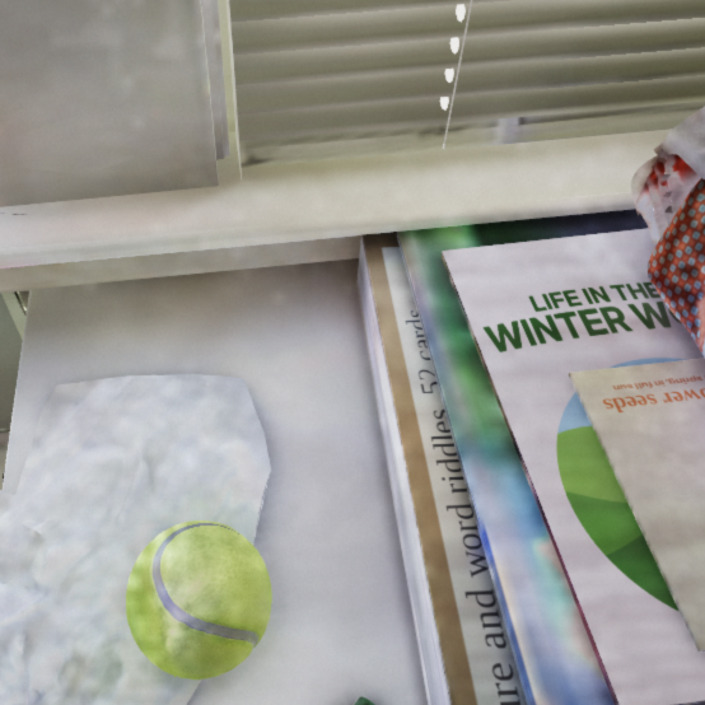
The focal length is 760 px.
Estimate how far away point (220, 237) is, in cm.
42.6
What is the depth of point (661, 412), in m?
0.347
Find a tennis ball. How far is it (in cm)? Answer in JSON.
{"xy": [187, 610], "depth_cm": 30.2}
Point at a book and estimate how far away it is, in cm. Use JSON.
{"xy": [586, 311], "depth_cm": 39.1}
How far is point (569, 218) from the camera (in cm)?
44.3
